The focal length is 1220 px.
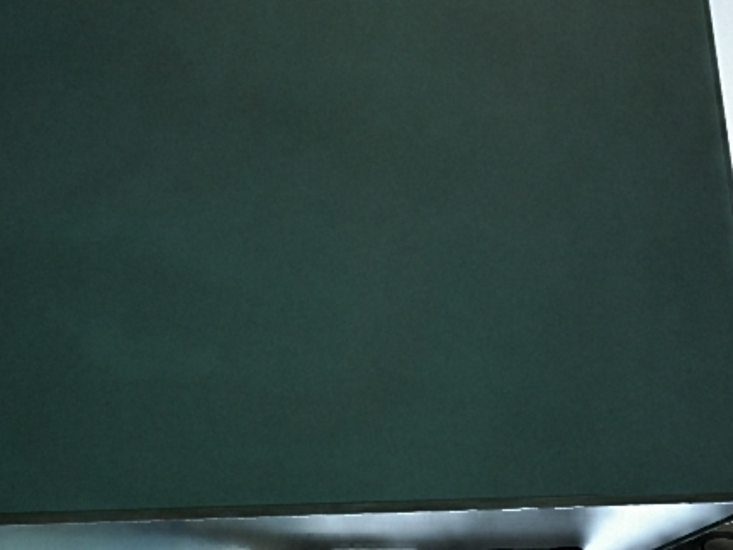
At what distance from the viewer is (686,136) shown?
106 millimetres

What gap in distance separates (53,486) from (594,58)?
0.06m

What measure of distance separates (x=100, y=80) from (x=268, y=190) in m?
0.02

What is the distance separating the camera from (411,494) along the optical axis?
9.5cm

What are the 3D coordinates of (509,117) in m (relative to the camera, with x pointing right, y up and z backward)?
(0.012, 0.014, -0.106)

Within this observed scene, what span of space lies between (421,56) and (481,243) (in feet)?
0.06

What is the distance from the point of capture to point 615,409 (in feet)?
0.32

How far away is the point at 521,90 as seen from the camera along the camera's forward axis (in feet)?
0.35

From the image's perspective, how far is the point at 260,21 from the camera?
10.8cm

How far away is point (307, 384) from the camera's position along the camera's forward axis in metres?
0.10

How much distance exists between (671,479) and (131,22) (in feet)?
0.20

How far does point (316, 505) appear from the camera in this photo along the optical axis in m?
0.10

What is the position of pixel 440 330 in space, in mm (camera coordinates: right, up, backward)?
(6, -5, -100)

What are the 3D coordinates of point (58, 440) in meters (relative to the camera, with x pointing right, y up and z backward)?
(-0.024, -0.013, -0.096)

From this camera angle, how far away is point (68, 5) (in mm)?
108

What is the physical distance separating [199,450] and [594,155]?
0.04m

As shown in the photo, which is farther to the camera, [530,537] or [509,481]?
[530,537]

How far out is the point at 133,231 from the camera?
0.10 meters

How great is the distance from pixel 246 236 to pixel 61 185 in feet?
0.05

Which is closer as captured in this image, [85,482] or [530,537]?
[85,482]
